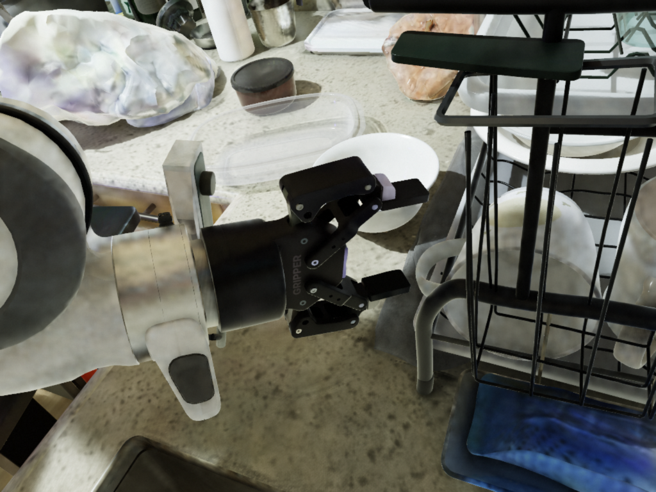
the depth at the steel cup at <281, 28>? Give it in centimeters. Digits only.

103.3

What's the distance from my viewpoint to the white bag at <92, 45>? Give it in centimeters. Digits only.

82.8

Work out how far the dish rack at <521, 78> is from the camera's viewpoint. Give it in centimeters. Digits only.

31.9

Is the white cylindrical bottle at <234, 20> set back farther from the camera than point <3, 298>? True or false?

True

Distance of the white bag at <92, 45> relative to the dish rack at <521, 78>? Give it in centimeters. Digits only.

73.2

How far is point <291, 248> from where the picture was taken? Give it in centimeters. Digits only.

36.3

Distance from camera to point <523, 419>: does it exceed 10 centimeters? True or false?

True

